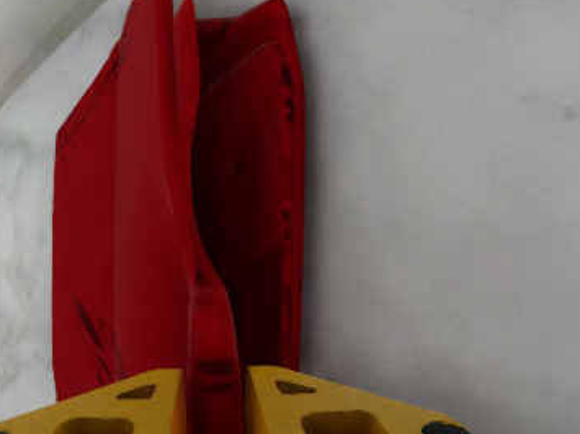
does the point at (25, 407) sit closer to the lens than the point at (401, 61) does no
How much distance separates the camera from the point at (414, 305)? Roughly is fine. Estimated at 10 cm.
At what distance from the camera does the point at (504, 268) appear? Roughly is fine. About 9 cm from the camera.
